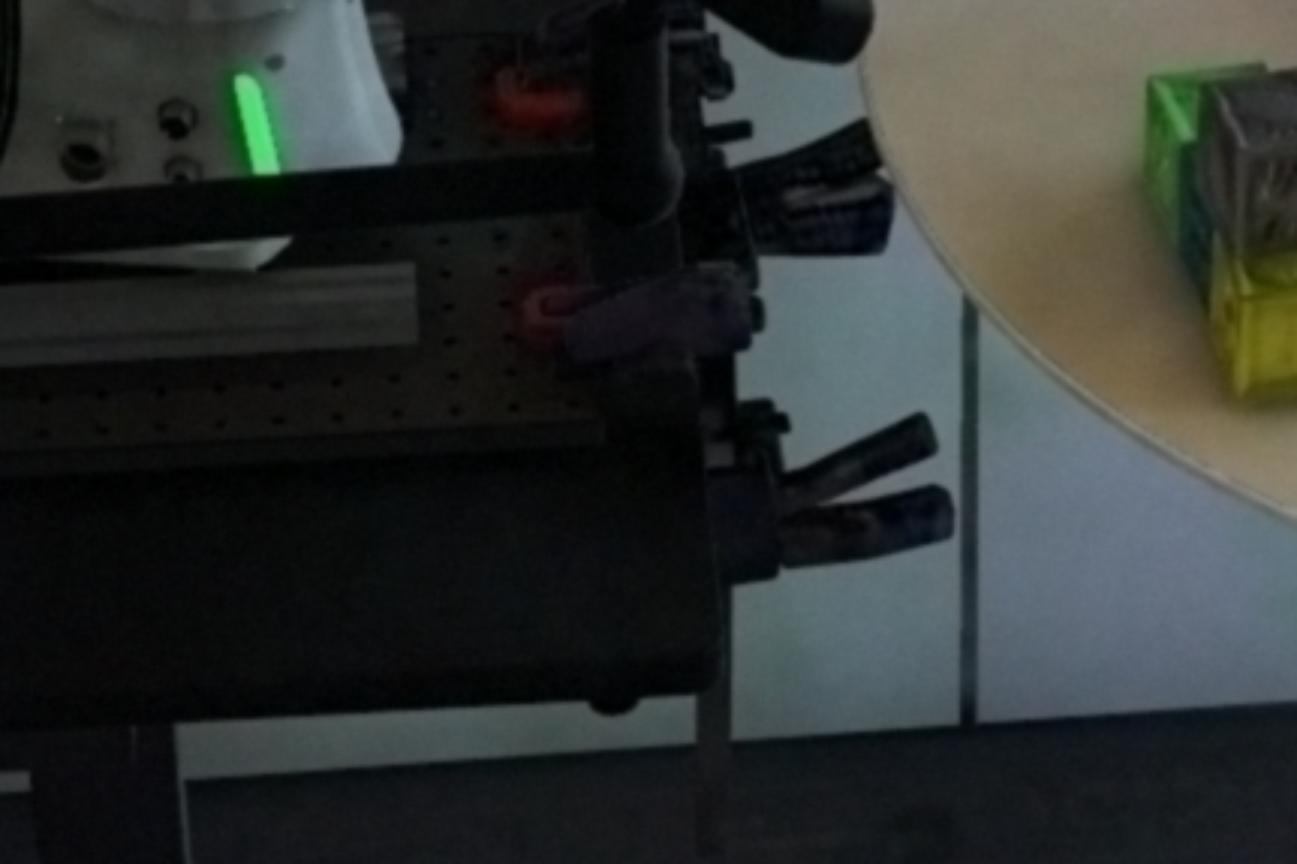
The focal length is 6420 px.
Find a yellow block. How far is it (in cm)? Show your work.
Position in the image: (1271, 350)
Opposite edges: (1287, 252), (1287, 400)
Apparent size = 400 − 252 = 148 px
Actual size ≈ 6.2 cm
Distance from the camera = focal length × actual size ÷ apparent size = 6420 × 6.2 ÷ 148 = 268.9 cm
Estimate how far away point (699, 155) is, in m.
2.968
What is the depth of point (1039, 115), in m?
2.826
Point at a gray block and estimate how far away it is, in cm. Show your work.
Position in the image: (1280, 142)
Opposite edges: (1266, 72), (1291, 252)
Apparent size = √((1291 − 1266)² + (252 − 72)²) = 182 px
Actual size ≈ 7.5 cm
Distance from the camera = focal length × actual size ÷ apparent size = 6420 × 7.5 ÷ 182 = 264.6 cm
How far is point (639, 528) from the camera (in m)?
2.717
